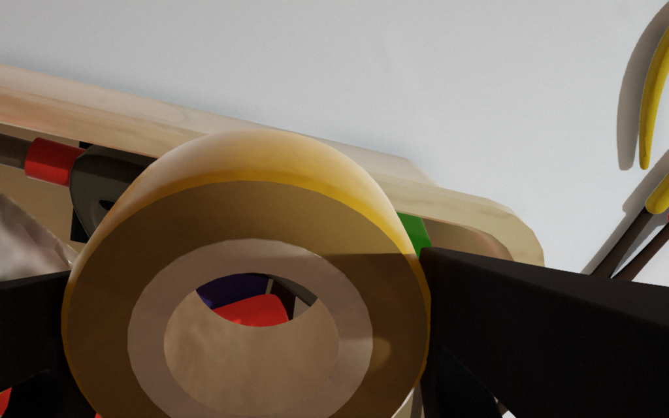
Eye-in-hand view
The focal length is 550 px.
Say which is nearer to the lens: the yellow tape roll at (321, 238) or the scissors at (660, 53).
The yellow tape roll is nearer.

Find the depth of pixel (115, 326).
Around 6.1 cm.

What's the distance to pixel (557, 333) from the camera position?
The depth is 3.1 cm.

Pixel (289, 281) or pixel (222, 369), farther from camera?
Pixel (289, 281) is further.

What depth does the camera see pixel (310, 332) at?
About 7.8 cm.

